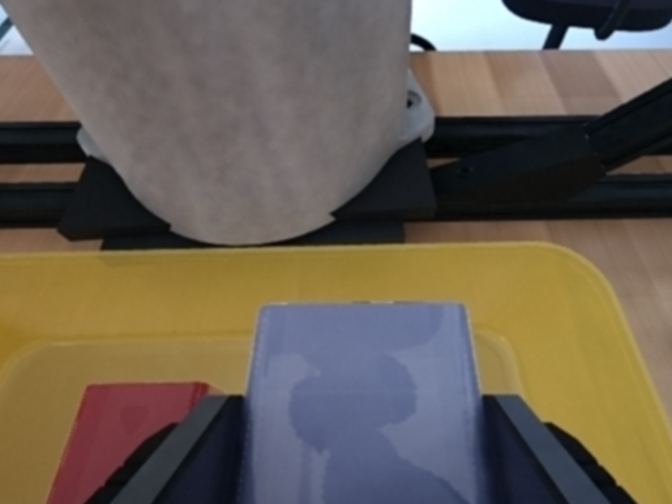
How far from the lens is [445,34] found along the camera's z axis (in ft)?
5.34

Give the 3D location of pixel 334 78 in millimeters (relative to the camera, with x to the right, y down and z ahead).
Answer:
(0, -61, 127)

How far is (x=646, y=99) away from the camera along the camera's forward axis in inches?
5.88

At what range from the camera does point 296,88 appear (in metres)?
0.12

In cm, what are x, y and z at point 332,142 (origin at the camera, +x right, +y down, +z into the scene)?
(-0.1, -4.4, 14.4)

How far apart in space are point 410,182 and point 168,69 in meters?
0.11

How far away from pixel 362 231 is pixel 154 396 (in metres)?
0.10

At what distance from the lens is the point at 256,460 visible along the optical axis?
0.06m

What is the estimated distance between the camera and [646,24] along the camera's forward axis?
82.8cm

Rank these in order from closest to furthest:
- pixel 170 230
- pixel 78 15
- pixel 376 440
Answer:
pixel 376 440 → pixel 78 15 → pixel 170 230

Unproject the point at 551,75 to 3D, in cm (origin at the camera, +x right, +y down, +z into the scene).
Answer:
(17.4, -14.3, 27.6)

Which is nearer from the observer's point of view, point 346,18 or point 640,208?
point 346,18

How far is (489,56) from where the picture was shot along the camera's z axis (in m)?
0.29

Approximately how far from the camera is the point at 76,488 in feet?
0.42

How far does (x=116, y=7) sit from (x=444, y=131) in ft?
0.58

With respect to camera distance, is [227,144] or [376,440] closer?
[376,440]

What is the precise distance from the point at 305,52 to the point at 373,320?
88 mm

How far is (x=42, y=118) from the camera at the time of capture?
0.914 feet

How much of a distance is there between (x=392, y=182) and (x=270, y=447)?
132 mm

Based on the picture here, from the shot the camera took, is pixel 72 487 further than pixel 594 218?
No

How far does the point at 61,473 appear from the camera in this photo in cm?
13.0

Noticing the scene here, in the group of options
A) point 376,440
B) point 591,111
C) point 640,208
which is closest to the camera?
point 376,440

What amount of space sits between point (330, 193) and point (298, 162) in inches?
0.93
